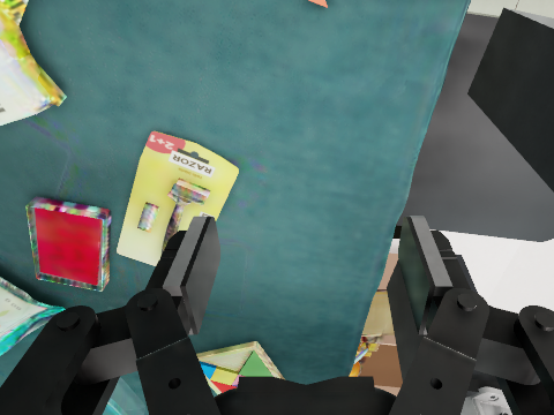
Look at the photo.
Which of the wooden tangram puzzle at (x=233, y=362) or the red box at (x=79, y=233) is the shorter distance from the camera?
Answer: The red box
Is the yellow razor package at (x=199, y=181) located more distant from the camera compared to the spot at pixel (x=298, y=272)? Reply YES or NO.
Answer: NO
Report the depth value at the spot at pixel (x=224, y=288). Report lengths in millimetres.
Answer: About 521 mm
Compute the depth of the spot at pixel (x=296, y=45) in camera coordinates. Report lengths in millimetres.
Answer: About 335 mm
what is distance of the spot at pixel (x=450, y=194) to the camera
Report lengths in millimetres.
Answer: About 1025 mm
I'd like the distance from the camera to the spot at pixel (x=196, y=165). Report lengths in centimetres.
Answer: About 41.1 cm
